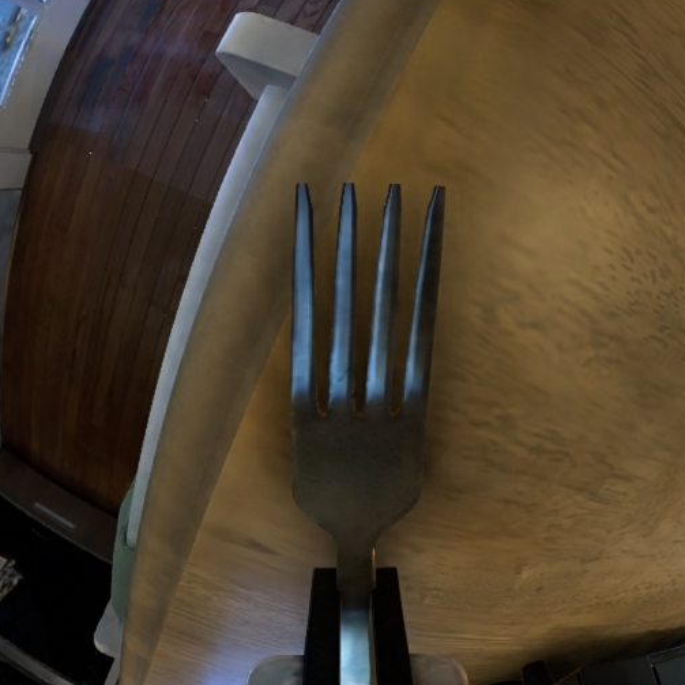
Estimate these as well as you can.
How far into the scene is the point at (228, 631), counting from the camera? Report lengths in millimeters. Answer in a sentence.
The range from the camera to the point at (228, 631) is 125mm.
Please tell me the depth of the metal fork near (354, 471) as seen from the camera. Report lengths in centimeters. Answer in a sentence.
Along the camera's viewing axis, the metal fork near (354, 471) is 7.9cm out.
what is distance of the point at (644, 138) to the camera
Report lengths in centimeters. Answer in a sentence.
Relative to the camera, the point at (644, 138) sits at a depth of 6.4cm.
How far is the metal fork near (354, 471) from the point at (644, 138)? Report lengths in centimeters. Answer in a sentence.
As the crow flies, the metal fork near (354, 471) to the point at (644, 138) is 10.1cm.
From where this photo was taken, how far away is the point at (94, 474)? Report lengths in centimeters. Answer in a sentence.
The distance from the camera to the point at (94, 474) is 125.2cm.
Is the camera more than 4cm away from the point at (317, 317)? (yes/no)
yes
